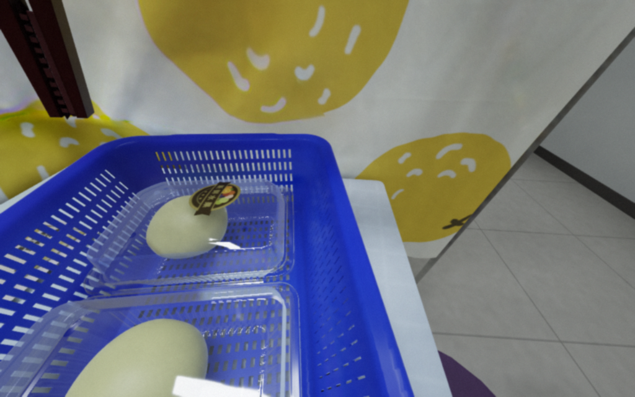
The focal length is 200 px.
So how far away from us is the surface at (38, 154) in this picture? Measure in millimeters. 339 mm
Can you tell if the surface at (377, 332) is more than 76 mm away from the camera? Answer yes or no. yes
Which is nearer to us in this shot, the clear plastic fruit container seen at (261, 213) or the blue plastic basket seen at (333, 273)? the blue plastic basket
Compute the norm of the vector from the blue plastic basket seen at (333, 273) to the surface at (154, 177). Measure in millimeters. 263 mm
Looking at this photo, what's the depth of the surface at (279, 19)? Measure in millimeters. 227 mm
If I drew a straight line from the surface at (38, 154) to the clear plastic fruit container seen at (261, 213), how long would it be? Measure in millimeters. 458 mm
